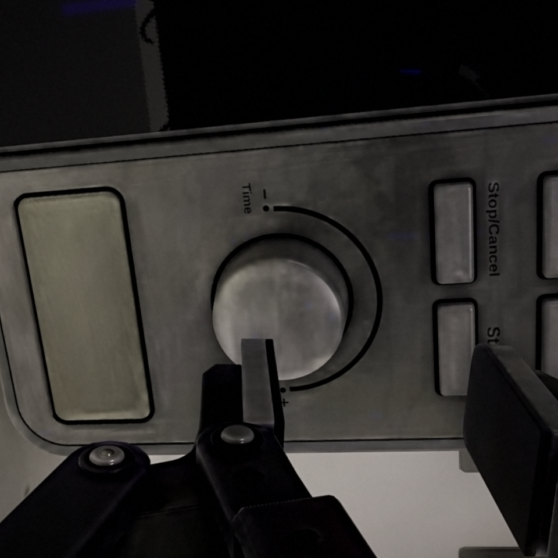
Only counting the approach direction, the spot at x=192, y=23 is forward of the fingertip plane by 3 centimeters.
To face the spot at x=192, y=23 head-on, the arm should shift in its camera frame up.
In the eye-in-hand camera, the up/down gap between the gripper's aim and the spot at x=506, y=95 is 5 centimeters up.
In the photo, the spot at x=506, y=95 is found to the right of the gripper.
